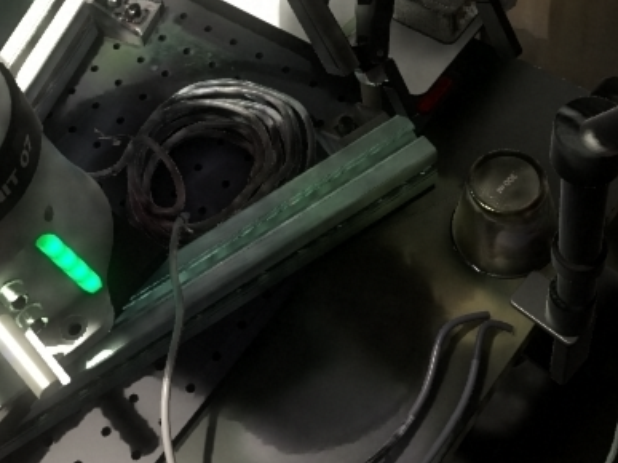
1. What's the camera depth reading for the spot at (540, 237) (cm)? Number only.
67.3
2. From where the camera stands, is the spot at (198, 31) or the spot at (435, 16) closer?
spot at (435, 16)
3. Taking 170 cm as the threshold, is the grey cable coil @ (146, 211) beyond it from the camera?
Nope.
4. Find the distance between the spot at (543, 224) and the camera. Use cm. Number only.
66.8
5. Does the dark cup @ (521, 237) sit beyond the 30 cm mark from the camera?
Yep.
